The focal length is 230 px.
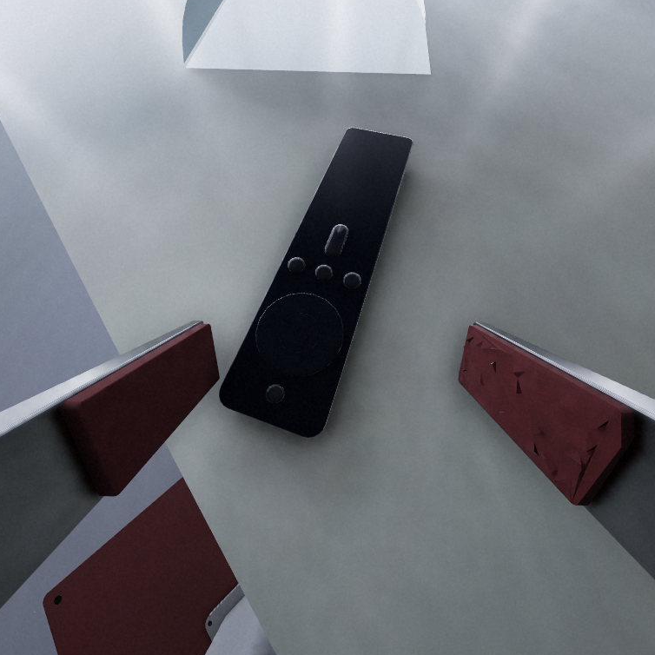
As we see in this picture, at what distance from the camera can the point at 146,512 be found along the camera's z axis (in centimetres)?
42.9

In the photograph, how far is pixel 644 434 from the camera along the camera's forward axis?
0.113ft

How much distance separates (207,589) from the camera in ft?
1.28

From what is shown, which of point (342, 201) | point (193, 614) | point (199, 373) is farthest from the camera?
point (193, 614)

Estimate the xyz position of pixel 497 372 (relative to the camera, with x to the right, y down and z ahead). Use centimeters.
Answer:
(4.6, 1.2, 6.2)

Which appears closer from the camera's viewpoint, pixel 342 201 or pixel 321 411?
pixel 321 411

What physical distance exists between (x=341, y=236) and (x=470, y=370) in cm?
6.8

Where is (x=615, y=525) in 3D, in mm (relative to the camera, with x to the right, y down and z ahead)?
(47, 32, 38)

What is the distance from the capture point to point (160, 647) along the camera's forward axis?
1.207 feet

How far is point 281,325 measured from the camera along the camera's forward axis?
0.08m

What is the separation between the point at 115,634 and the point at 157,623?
0.07m

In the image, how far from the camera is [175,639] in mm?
371

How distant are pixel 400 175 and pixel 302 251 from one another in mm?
62

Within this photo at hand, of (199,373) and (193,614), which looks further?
(193,614)

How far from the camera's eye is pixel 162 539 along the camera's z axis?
41.5cm

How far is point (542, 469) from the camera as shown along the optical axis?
0.05m

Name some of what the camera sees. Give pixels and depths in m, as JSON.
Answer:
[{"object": "short black remote control", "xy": [356, 184], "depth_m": 0.107}]

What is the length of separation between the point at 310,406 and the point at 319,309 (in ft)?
0.11
